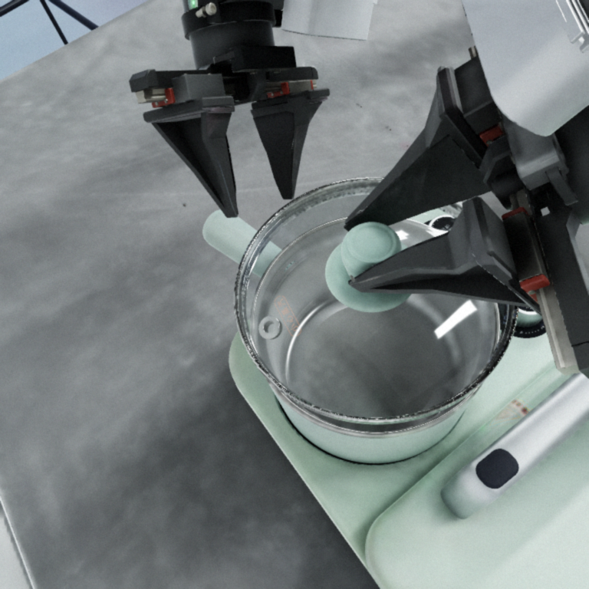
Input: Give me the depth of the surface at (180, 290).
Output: 52.4 cm.
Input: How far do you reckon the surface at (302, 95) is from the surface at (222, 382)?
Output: 25.6 cm.
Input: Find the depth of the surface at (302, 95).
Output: 37.6 cm.
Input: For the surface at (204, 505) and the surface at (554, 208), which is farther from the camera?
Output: The surface at (204, 505).
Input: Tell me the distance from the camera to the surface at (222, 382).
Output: 46.9 cm.
